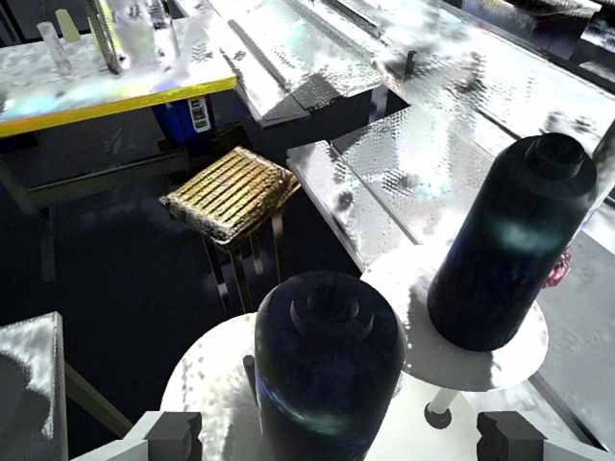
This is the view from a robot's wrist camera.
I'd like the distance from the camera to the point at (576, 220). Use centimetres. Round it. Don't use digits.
eighteen centimetres
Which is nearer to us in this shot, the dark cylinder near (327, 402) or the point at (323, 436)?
the dark cylinder near (327, 402)
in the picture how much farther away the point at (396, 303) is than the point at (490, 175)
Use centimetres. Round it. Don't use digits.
nine centimetres
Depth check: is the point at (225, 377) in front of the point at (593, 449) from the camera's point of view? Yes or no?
no
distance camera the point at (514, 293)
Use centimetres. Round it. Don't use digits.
twenty-one centimetres
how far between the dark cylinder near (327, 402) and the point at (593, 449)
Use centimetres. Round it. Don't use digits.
seven centimetres
